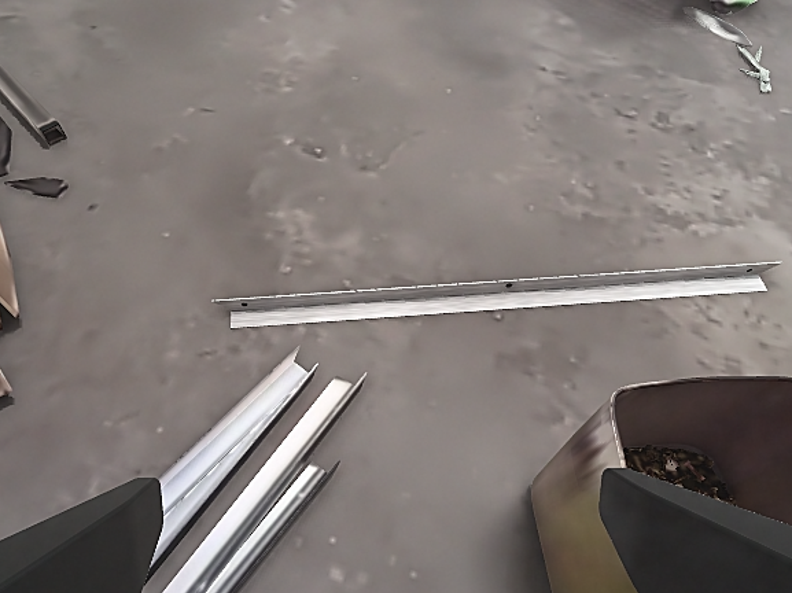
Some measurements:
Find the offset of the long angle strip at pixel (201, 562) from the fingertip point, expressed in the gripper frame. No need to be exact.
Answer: Left 11 centimeters; down 18 centimeters; forward 24 centimeters.
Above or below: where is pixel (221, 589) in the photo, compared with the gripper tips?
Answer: Below.
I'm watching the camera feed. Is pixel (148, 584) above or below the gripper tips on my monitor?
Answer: Below.
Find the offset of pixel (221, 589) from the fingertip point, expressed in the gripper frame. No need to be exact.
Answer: Left 9 centimeters; down 19 centimeters; forward 23 centimeters.
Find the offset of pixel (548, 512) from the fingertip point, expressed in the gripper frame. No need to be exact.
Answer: Right 12 centimeters; down 14 centimeters; forward 22 centimeters.
